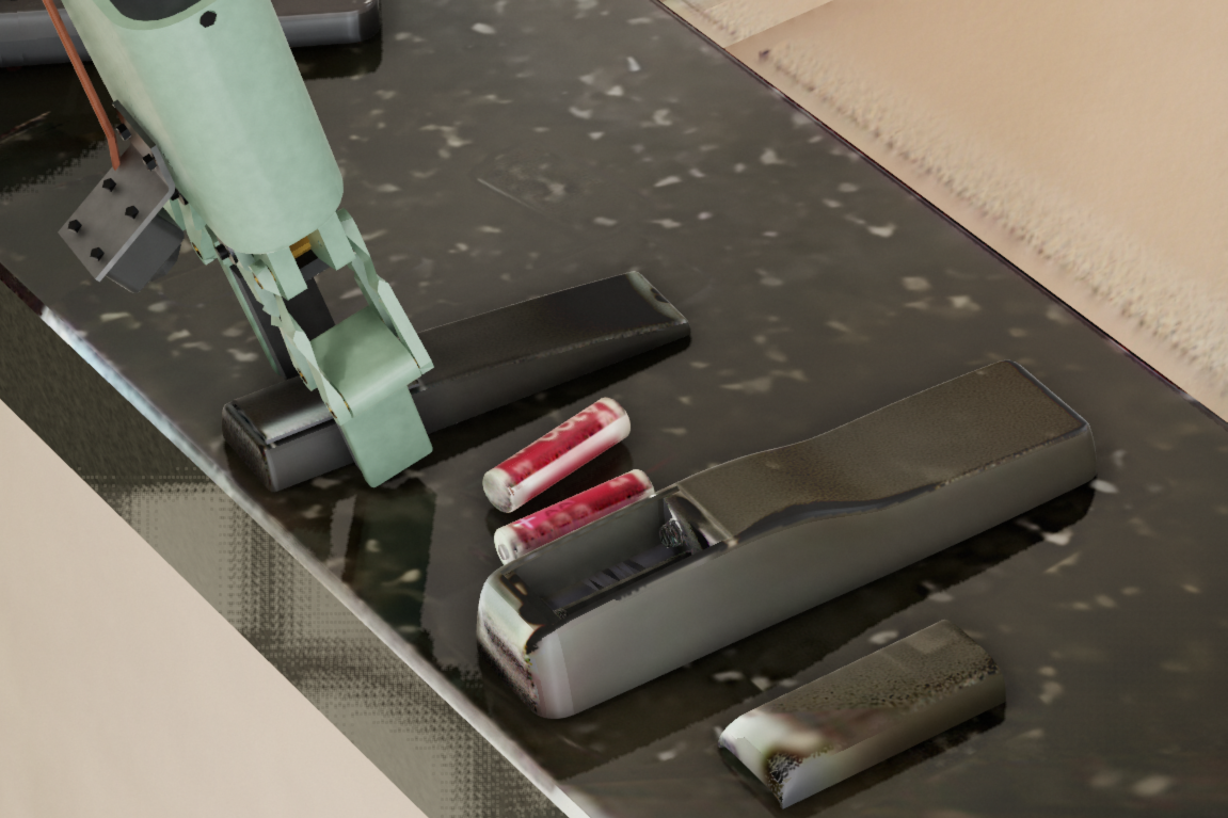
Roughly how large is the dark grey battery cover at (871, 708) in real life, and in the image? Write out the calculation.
True span ≈ 8.0 cm
Endpoints: (748, 768), (987, 653)
Apparent span = √((987 − 748)² + (768 − 653)²) = 265 px
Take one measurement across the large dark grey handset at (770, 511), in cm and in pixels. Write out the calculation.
True span ≈ 5.0 cm
Endpoints: (746, 455), (813, 606)
Apparent span = √((813 − 746)² + (606 − 455)²) = 165 px
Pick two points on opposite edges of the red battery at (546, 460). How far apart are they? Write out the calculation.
True span ≈ 5.2 cm
Endpoints: (488, 498), (625, 410)
Apparent span = √((625 − 488)² + (498 − 410)²) = 163 px
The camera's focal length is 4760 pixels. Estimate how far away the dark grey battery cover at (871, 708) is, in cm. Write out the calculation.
Depth = focal length × true span ÷ apparent span = 4760 × 8.0 ÷ 265 = 143.7 cm
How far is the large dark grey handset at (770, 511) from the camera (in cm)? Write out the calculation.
Depth = focal length × true span ÷ apparent span = 4760 × 5.0 ÷ 165 = 144.2 cm
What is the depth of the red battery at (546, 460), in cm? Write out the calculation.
Depth = focal length × true span ÷ apparent span = 4760 × 5.2 ÷ 163 = 151.9 cm
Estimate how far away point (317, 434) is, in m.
1.465
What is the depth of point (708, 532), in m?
1.393
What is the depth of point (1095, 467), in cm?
144.7
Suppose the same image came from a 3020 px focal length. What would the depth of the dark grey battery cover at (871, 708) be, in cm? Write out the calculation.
Depth = focal length × true span ÷ apparent span = 3020 × 8.0 ÷ 265 = 91.2 cm
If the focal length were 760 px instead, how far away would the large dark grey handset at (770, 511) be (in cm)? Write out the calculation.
Depth = focal length × true span ÷ apparent span = 760 × 5.0 ÷ 165 = 23.0 cm
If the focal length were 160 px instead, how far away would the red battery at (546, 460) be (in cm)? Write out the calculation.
Depth = focal length × true span ÷ apparent span = 160 × 5.2 ÷ 163 = 5.1 cm
